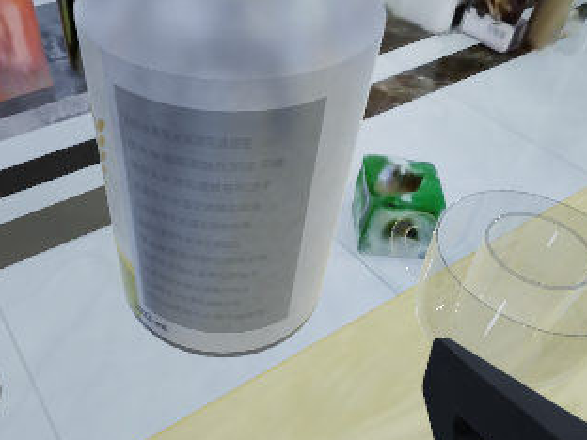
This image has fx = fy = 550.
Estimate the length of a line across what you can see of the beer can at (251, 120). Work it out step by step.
Actual size ≈ 5.8 cm
Endpoints: (88, 91), (357, 139)
Apparent size = √((357 − 88)² + (139 − 91)²) = 273 px
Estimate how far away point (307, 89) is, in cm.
10.0
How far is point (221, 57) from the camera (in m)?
0.094
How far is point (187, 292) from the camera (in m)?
0.141
